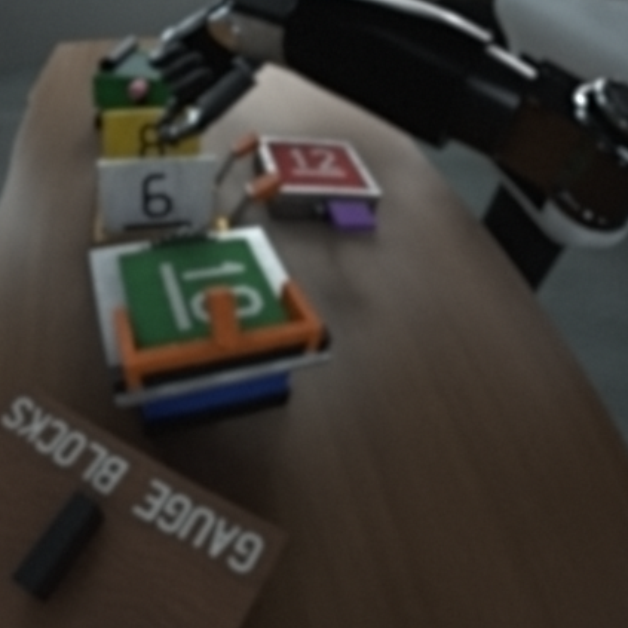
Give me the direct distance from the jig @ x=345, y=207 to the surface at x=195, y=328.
Best guess: 10.1 in.
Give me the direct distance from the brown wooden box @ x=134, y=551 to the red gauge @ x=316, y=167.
Best guess: 20.6 in.
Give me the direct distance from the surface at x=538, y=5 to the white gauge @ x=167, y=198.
Best guess: 20.9 in.
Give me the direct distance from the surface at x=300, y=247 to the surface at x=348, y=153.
Best guess: 7.5 in.
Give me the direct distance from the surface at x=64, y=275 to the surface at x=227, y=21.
Best guess: 11.9 in.
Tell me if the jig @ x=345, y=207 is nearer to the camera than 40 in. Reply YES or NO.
YES
